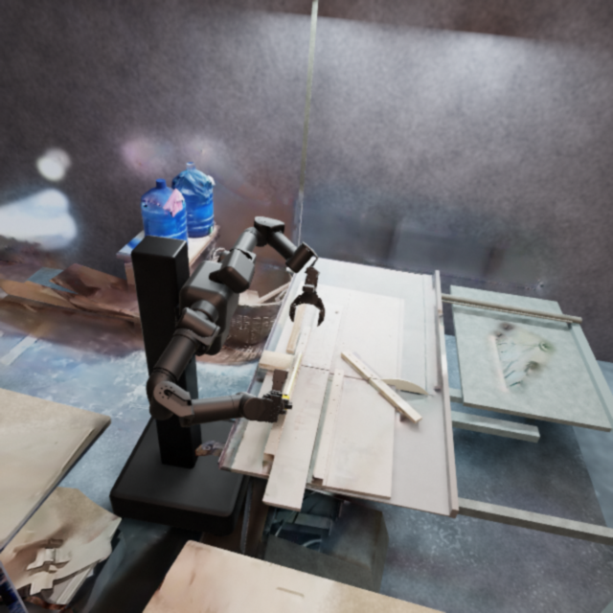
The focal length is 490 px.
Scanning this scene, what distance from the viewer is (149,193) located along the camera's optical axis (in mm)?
2916

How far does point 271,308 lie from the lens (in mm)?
3240

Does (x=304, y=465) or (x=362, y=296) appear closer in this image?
(x=304, y=465)

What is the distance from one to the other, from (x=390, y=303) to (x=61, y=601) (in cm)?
195.5

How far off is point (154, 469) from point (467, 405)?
59.58 inches

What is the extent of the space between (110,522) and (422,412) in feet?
4.77

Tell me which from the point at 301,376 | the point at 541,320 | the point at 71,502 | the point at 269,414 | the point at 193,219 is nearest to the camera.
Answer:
the point at 269,414

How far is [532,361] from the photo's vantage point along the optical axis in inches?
98.22

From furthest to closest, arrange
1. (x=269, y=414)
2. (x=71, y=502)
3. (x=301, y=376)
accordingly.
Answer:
(x=71, y=502) > (x=301, y=376) > (x=269, y=414)

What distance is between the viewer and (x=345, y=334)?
2.35 meters

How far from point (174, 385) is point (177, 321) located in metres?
0.32

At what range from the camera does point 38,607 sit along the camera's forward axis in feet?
6.42

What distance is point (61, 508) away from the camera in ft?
7.18

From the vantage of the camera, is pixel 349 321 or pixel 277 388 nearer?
pixel 277 388

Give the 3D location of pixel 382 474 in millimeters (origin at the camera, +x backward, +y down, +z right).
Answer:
(-1717, 588, 267)

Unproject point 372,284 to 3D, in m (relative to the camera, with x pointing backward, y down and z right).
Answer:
(-2.771, -0.122, 0.371)

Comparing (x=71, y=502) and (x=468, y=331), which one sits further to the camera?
(x=468, y=331)

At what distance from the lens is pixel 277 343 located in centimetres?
228.7

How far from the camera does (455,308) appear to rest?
2.84 metres

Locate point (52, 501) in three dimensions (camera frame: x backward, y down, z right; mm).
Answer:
(-2190, 870, -1135)

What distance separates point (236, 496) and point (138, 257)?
1233 millimetres

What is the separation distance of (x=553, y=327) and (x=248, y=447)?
1920mm

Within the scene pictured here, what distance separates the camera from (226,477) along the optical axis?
2367mm
